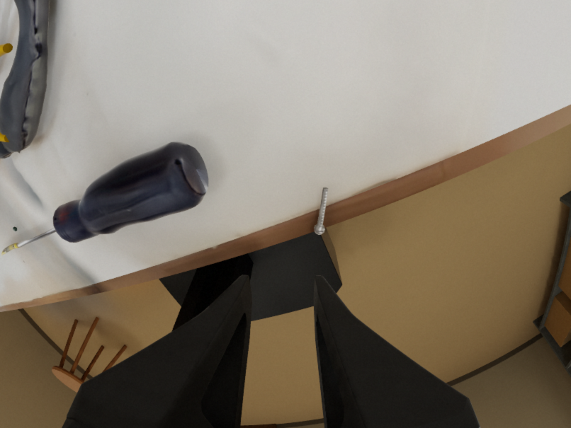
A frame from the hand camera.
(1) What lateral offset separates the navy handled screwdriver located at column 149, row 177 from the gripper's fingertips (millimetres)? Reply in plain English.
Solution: The side-to-side move that centers the gripper on the navy handled screwdriver located at column 149, row 177 is 56 mm left.
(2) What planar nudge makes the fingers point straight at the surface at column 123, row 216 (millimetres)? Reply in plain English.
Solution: In the plane perpendicular to the gripper's axis, the tool must move to align with the surface at column 123, row 216 by 75 mm left and 20 mm up.
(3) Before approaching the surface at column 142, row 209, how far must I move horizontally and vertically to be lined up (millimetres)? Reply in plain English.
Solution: Aligning the claw with the surface at column 142, row 209 in the gripper frame takes 62 mm left and 24 mm up.
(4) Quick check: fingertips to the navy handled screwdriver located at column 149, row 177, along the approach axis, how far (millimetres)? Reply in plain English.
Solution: In the pointing direction, the distance still to close between the jaws and the navy handled screwdriver located at column 149, row 177 is 19 mm.
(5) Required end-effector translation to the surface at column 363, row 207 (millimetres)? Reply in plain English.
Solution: I can touch the surface at column 363, row 207 with my fingertips by moving 41 mm right, 9 mm up and 49 mm forward.
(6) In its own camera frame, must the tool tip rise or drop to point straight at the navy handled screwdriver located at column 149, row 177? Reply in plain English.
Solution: Pointing the TCP at the navy handled screwdriver located at column 149, row 177 means moving it in the image up.
